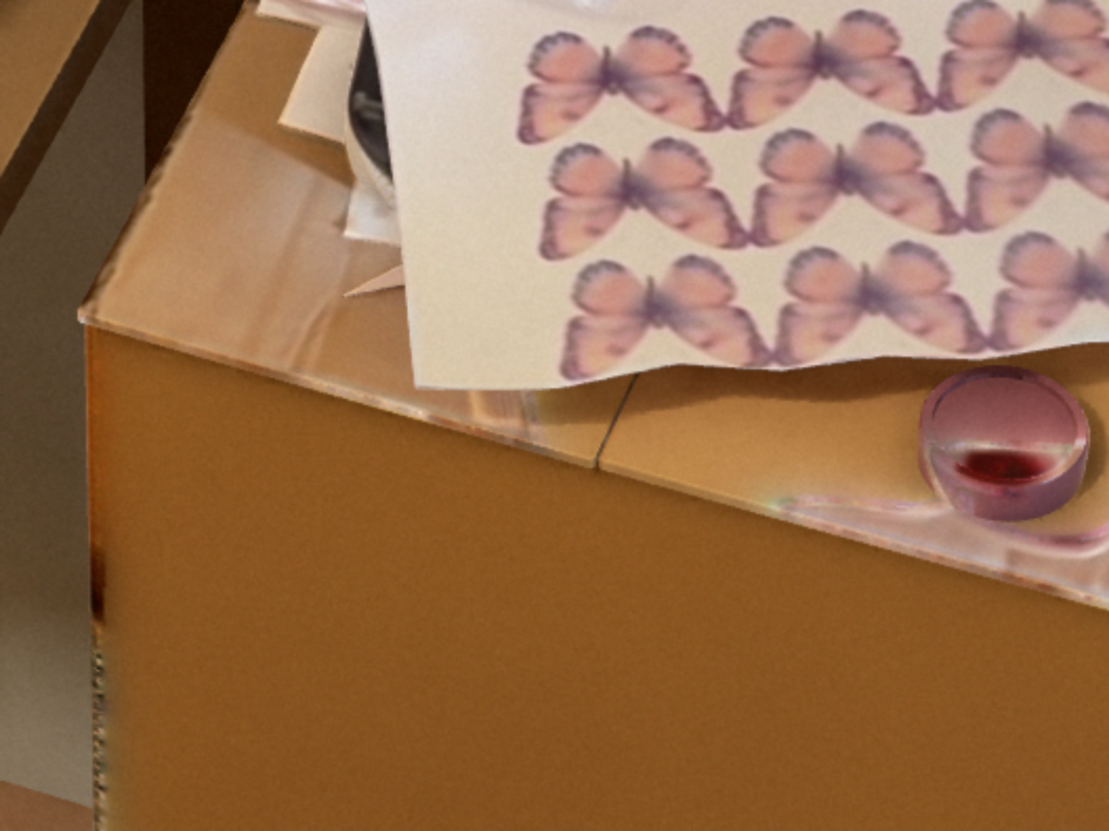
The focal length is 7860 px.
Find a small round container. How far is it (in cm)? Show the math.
Location: (1023, 464)
Endpoints: (918, 438), (1087, 448)
Size in pixels = √((1087 - 918)² + (448 - 438)²) = 169 px
Actual size ≈ 4.6 cm
Depth = focal length · actual size / size in pixels = 7860 · 4.6 / 169 = 213.9 cm
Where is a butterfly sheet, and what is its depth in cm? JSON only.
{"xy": [710, 210], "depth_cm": 212.9}
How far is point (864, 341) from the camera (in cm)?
209.9
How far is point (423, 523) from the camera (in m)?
2.163
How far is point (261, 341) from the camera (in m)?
2.131
